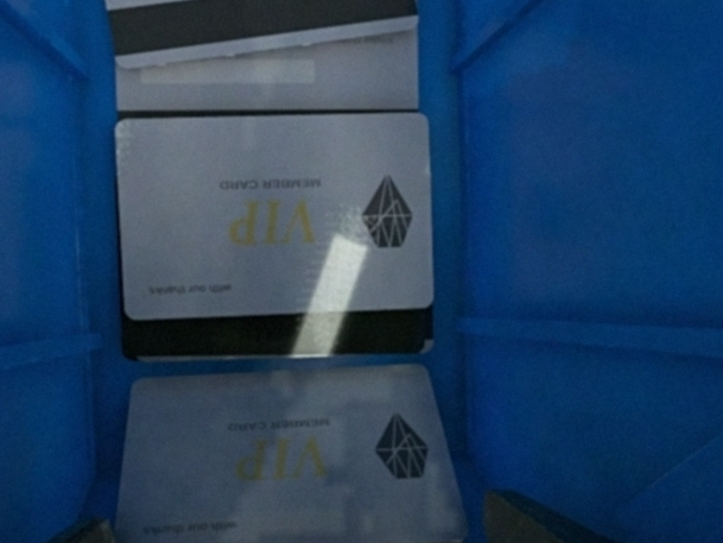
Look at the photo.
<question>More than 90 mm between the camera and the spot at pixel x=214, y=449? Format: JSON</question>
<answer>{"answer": true}</answer>
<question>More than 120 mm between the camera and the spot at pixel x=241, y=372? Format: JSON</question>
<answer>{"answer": true}</answer>
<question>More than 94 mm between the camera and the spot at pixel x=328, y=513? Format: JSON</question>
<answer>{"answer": true}</answer>
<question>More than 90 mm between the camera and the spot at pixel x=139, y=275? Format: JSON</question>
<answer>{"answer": true}</answer>
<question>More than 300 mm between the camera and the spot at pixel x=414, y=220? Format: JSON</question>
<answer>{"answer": false}</answer>
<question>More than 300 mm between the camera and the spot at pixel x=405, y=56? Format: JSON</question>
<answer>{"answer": false}</answer>
